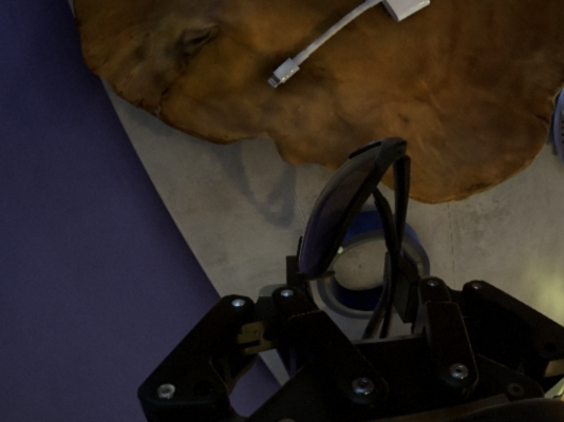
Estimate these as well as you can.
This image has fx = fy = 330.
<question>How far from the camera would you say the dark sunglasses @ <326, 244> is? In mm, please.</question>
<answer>120</answer>
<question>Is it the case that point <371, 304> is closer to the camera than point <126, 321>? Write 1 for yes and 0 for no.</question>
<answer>0</answer>
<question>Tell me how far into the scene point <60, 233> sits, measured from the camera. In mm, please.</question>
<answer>174</answer>
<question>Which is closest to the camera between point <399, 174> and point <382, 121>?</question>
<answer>point <399, 174></answer>
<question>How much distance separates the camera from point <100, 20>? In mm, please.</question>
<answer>156</answer>
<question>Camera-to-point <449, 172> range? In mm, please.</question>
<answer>189</answer>
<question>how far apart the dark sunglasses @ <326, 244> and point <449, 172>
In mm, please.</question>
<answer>120</answer>
